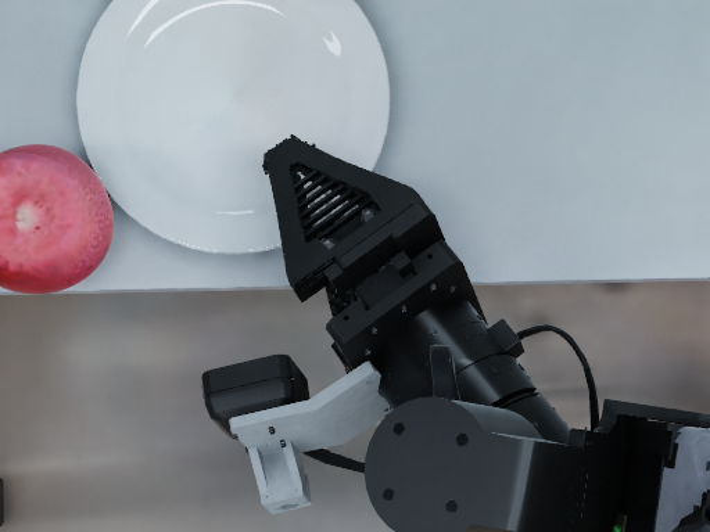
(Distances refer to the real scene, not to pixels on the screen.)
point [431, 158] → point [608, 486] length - 0.230 meters.
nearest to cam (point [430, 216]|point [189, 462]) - Point [430, 216].
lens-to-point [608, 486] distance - 0.790 meters.
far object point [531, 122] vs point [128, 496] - Point [128, 496].
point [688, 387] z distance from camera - 1.690 meters.
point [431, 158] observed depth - 0.955 meters.
